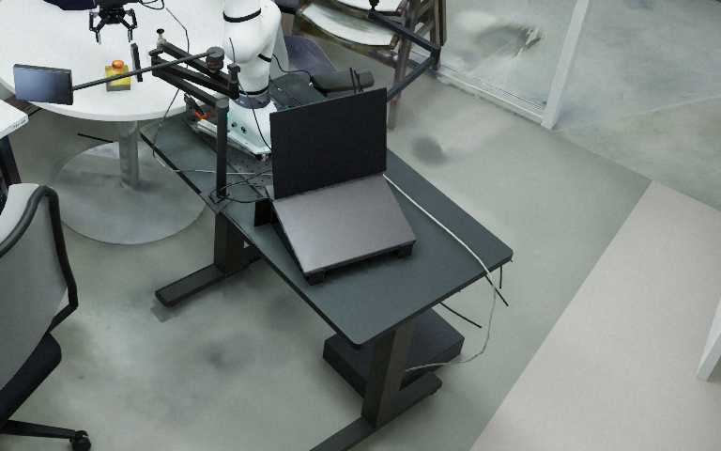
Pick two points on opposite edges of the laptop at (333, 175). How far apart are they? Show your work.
Physical size ≈ 44.0 cm
Endpoints: (317, 101), (353, 262)
Apparent size = √((353 − 317)² + (262 − 101)²) = 165 px
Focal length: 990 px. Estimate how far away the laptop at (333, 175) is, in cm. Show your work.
Distance = focal length × physical size / apparent size = 990 × 44.0 / 165 = 264.0 cm
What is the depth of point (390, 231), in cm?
275.1
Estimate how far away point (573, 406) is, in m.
3.42
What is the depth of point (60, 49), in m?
3.31
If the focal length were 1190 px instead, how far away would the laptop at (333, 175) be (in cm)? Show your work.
Distance = focal length × physical size / apparent size = 1190 × 44.0 / 165 = 317.3 cm
